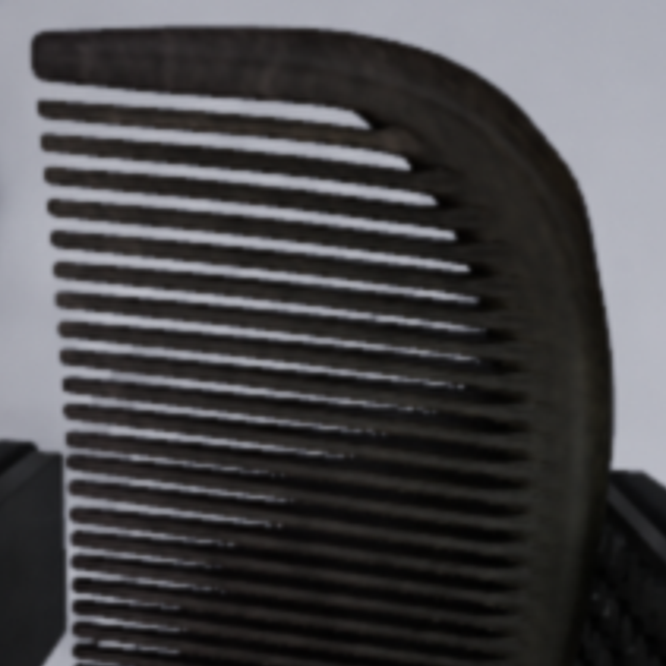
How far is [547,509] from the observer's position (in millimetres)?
90

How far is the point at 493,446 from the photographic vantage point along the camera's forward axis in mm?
90

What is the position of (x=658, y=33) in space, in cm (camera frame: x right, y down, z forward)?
(7.1, -6.4, 23.7)

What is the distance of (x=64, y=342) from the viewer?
0.25 meters

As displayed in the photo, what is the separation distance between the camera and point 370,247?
0.09 meters

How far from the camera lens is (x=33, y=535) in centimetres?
9.3

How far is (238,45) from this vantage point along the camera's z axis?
0.08 meters

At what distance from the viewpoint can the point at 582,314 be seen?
8.5cm

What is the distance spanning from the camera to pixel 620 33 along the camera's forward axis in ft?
0.78

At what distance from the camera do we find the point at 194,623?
3.86 inches
